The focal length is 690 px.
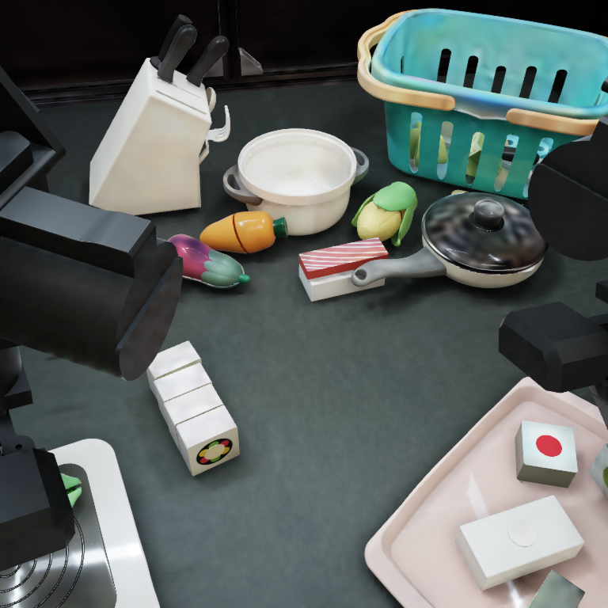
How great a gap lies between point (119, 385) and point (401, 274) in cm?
25.8

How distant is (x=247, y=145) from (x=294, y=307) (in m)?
0.187

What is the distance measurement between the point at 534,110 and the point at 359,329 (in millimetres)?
256

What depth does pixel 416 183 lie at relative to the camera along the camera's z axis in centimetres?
75.9

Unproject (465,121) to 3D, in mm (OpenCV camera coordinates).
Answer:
(157, -178, 677)

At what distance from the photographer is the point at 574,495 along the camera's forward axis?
49.4 centimetres

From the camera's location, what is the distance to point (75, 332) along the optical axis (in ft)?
0.823

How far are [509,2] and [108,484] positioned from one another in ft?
2.578

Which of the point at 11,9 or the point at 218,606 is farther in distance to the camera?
the point at 11,9

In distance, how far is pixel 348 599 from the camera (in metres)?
0.442

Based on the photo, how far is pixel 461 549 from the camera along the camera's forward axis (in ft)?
1.505

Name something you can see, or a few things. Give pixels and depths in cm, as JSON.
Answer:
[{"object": "toy pan", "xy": [423, 268], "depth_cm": 62.4}, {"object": "teal basket", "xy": [486, 35], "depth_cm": 76.7}, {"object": "knife block", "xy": [150, 156], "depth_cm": 65.8}, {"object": "red striped block", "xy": [320, 264], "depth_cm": 61.3}, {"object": "white pot", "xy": [312, 177], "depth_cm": 75.3}, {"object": "cookware", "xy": [476, 226], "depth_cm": 63.5}]

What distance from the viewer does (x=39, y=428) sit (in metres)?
0.528

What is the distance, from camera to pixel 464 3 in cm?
89.1

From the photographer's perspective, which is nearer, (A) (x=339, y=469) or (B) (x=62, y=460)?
(B) (x=62, y=460)

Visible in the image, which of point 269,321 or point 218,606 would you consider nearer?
point 218,606

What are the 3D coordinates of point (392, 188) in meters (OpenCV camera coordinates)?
(0.086, -0.113, 0.678)

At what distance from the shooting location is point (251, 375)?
1.864 feet
